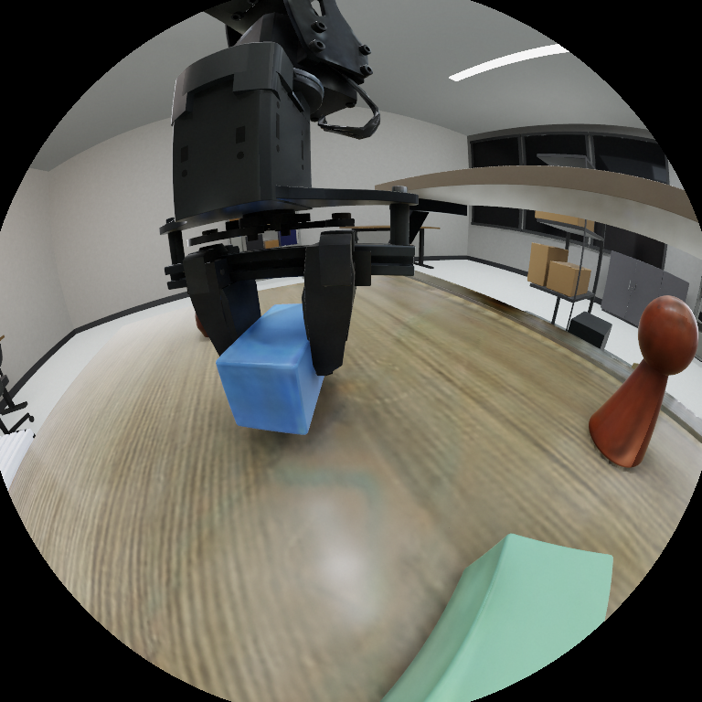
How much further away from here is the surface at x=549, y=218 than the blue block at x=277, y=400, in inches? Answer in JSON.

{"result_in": 34.9}

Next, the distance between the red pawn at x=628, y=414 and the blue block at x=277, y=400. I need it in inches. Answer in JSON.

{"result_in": 5.6}

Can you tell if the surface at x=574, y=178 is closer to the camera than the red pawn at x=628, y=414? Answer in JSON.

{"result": false}

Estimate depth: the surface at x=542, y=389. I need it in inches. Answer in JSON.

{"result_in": 4.5}

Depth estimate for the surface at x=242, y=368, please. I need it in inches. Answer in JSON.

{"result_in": 2.9}

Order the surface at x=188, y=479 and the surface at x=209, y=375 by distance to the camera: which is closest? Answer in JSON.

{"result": "surface at x=188, y=479"}

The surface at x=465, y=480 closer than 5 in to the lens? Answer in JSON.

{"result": true}

